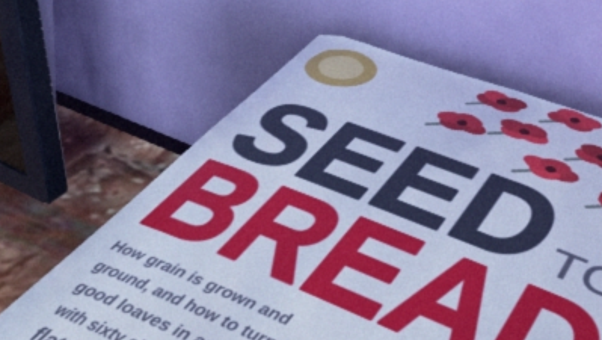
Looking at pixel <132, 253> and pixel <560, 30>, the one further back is pixel <560, 30>.
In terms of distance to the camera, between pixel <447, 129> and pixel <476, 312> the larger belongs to pixel <447, 129>.
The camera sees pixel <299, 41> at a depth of 37.7 centimetres.
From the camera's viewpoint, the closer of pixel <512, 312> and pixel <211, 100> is pixel <512, 312>.
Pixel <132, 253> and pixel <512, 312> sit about 9.8 centimetres from each other.
